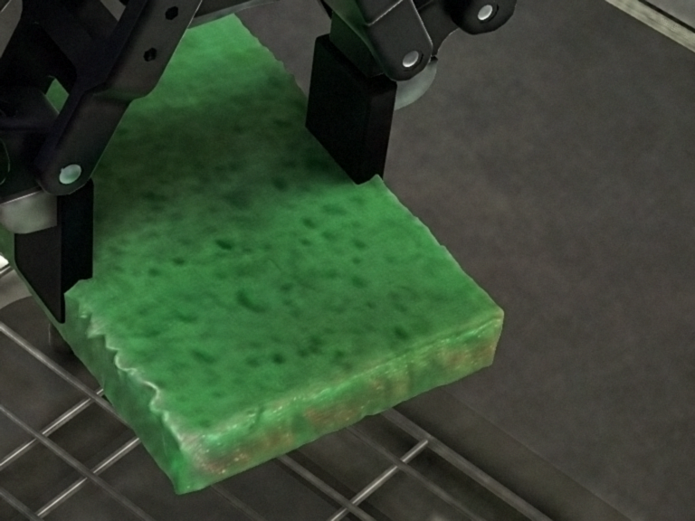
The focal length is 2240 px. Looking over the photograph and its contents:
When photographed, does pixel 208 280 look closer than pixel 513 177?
Yes

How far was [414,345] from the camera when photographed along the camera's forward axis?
448 mm

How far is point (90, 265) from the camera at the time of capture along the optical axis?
1.470 ft

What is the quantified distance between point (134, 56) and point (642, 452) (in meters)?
0.394

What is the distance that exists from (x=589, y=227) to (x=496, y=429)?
106 mm

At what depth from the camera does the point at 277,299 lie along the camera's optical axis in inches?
17.78

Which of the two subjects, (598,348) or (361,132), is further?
(598,348)

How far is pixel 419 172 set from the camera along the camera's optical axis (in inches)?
30.47

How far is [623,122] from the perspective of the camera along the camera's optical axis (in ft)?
2.305

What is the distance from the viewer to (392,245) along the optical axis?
0.467 meters

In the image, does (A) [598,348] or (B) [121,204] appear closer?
(B) [121,204]

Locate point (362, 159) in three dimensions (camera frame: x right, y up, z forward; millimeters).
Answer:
(3, 21, 475)

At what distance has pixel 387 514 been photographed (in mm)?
814

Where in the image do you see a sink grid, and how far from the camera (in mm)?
(422,433), 814 mm

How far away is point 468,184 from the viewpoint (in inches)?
29.95

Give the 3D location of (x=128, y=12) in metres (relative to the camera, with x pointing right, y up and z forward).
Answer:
(-0.039, 0.045, 0.405)
